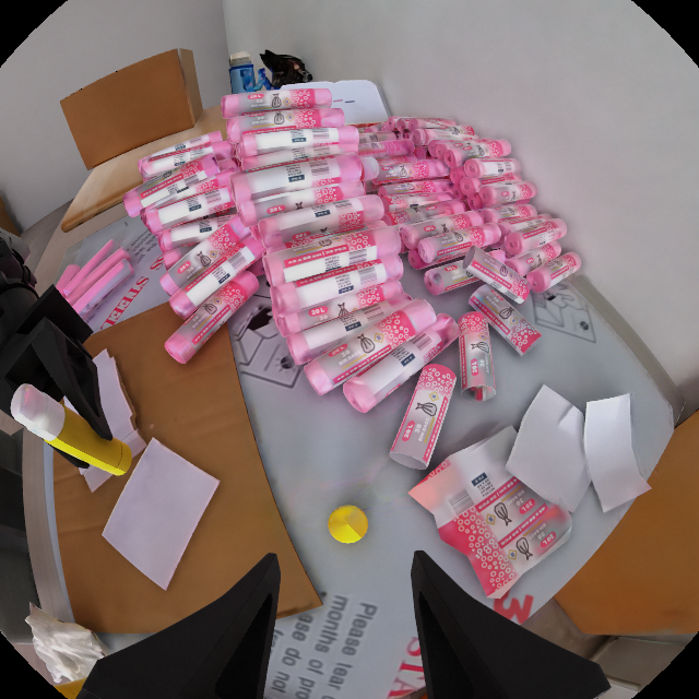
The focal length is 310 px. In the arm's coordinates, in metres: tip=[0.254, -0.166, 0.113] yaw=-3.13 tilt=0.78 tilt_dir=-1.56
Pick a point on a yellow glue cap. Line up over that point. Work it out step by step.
Yellow glue cap: at (341, 522)
Where the gripper would land: (348, 550)
Gap right in the image ≈ -0.004 m
Gap up in the image ≈ 0.020 m
Image right, in the arm's axes = (cos(yaw), sin(yaw)) = (cos(-3.13), sin(-3.13)) = (-1.000, -0.012)
Image up, in the arm's axes = (-sin(yaw), cos(yaw)) = (0.012, -1.000)
Move = gap right * image right + gap up * image up = -0.004 * (-1.000, -0.012) + 0.020 * (0.012, -1.000) = (0.004, -0.020) m
Goal = tip + move = (0.254, -0.166) + (0.004, -0.020) = (0.258, -0.186) m
Length of the move = sqrt(0.004^2 + (-0.020)^2) = 0.02040 m
Lined up to begin with (within 0.02 m)? 0.02040 >= 0.02, so no
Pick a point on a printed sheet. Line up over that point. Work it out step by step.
Printed sheet: at (520, 520)
Where the gripper would land: (348, 550)
Gap right in the image ≈ 0.130 m
Gap up in the image ≈ 0.008 m
Image right, in the arm's axes = (cos(yaw), sin(yaw)) = (cos(-3.13), sin(-3.13)) = (-1.000, -0.012)
Image up, in the arm's axes = (-sin(yaw), cos(yaw)) = (0.012, -1.000)
Move = gap right * image right + gap up * image up = 0.130 * (-1.000, -0.012) + 0.008 * (0.012, -1.000) = (-0.130, -0.010) m
Goal = tip + move = (0.254, -0.166) + (-0.130, -0.010) = (0.124, -0.176) m
Length of the move = sqrt((-0.130)^2 + (-0.010)^2) = 0.130 m
Lined up to begin with (within 0.02 m)? 0.130 >= 0.02, so no
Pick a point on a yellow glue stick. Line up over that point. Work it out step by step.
Yellow glue stick: at (98, 454)
Where the gripper would land: (348, 550)
Gap right in the image ≈ -0.150 m
Gap up in the image ≈ 0.037 m
Image right, in the arm's axes = (cos(yaw), sin(yaw)) = (cos(-3.13), sin(-3.13)) = (-1.000, -0.012)
Image up, in the arm's axes = (-sin(yaw), cos(yaw)) = (0.012, -1.000)
Move = gap right * image right + gap up * image up = -0.150 * (-1.000, -0.012) + 0.037 * (0.012, -1.000) = (0.150, -0.035) m
Goal = tip + move = (0.254, -0.166) + (0.150, -0.035) = (0.404, -0.201) m
Length of the move = sqrt(0.150^2 + (-0.035)^2) = 0.154 m
Lined up to begin with (within 0.02 m)? 0.154 >= 0.02, so no
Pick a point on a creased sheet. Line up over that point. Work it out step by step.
Creased sheet: at (560, 437)
Where the gripper would land: (348, 550)
Gap right in the image ≈ 0.188 m
Gap up in the image ≈ 0.073 m
Image right, in the arm's axes = (cos(yaw), sin(yaw)) = (cos(-3.13), sin(-3.13)) = (-1.000, -0.012)
Image up, in the arm's axes = (-sin(yaw), cos(yaw)) = (0.012, -1.000)
Move = gap right * image right + gap up * image up = 0.188 * (-1.000, -0.012) + 0.073 * (0.012, -1.000) = (-0.187, -0.075) m
Goal = tip + move = (0.254, -0.166) + (-0.187, -0.075) = (0.067, -0.241) m
Length of the move = sqrt((-0.187)^2 + (-0.075)^2) = 0.201 m
Lined up to begin with (within 0.02 m)? 0.201 >= 0.02, so no
